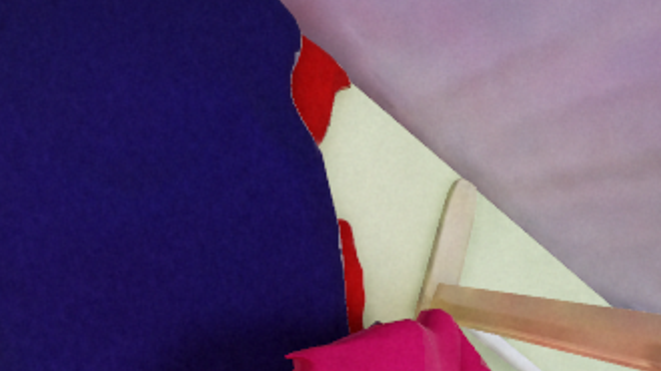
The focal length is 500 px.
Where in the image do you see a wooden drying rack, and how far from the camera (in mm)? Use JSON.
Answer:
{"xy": [647, 341], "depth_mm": 272}

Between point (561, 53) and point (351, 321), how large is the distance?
0.774ft

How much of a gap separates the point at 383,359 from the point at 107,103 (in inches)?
8.31

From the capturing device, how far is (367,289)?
15.69 inches

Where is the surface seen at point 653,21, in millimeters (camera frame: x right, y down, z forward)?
(182, -95, 297)

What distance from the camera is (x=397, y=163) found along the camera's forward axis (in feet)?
1.452

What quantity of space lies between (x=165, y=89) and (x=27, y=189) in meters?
0.101

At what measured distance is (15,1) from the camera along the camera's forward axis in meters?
0.268

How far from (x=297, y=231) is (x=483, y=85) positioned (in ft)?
0.629

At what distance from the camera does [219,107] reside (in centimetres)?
32.8

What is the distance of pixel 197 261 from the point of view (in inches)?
11.83

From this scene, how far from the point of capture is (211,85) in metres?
0.329

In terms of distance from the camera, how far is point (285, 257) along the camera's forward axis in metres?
0.334

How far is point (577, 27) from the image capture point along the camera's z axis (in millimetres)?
325

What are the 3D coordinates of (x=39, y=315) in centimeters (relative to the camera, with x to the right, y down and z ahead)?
(-15.2, 6.6, 24.9)
